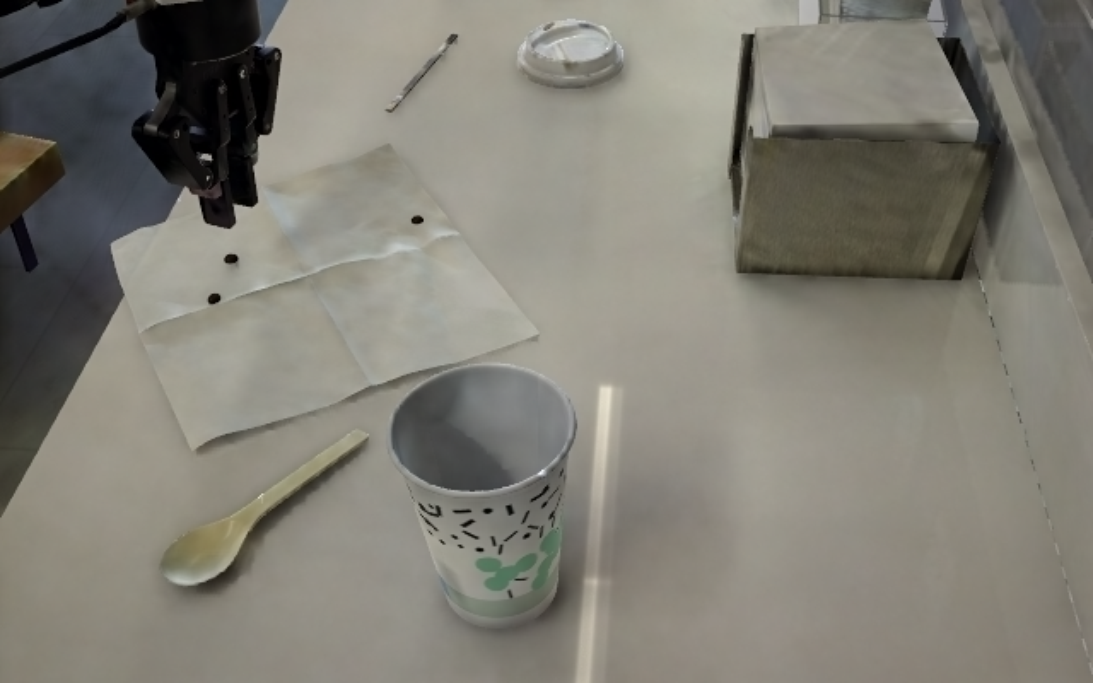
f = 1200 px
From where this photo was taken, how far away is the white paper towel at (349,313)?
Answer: ~31.8 inches.
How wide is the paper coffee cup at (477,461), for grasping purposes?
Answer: ~3.0 inches.
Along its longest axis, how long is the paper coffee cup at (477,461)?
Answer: ~5.2 inches.
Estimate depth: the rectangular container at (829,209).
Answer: ~31.5 inches.
